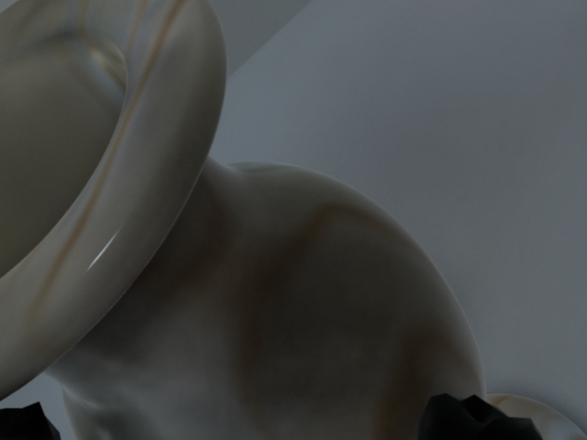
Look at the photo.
Determine whether the gripper is lined up with pixel (x=586, y=108) to a tolerance of 2 inches.
[a] Yes [b] No
Answer: b
Distance from the jaw tips to pixel (x=270, y=398) along the approach axis?
[a] 0.4 inches [b] 0.8 inches [c] 0.2 inches [d] 1.8 inches
Answer: b
Please estimate how far pixel (x=586, y=108) lies ahead of the gripper tips along its pointing axis.
[a] 8.9 inches [b] 12.9 inches [c] 6.1 inches
Answer: a
